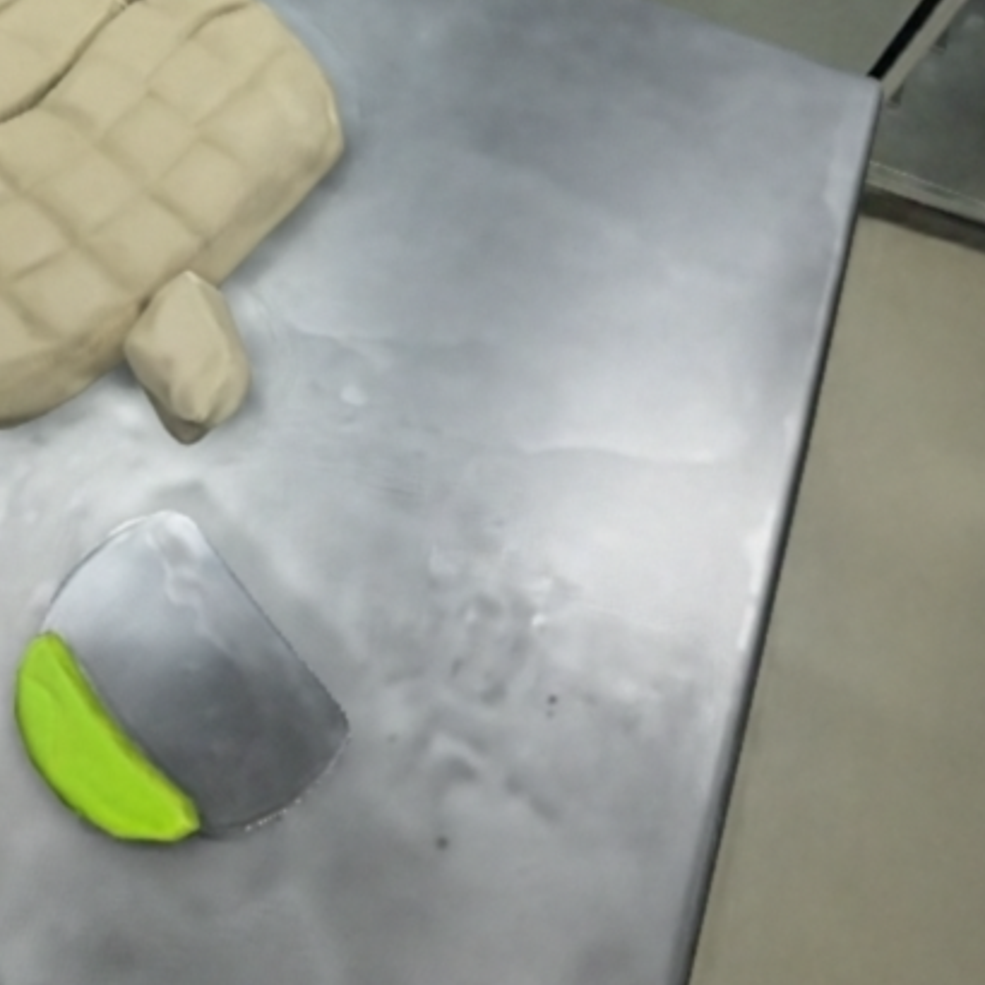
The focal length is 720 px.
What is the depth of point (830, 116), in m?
0.523
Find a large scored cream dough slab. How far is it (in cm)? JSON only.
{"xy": [82, 135], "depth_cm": 41.2}
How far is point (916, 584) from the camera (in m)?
1.301
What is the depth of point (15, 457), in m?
0.380
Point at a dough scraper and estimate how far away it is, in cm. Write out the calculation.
Pixel: (239, 741)
Edges: (62, 581), (257, 823)
Apparent size = √((257 - 62)² + (823 - 581)²) = 311 px
True size ≈ 15.1 cm
Distance = focal length × true size / apparent size = 720 × 15.1 / 311 = 35.0 cm
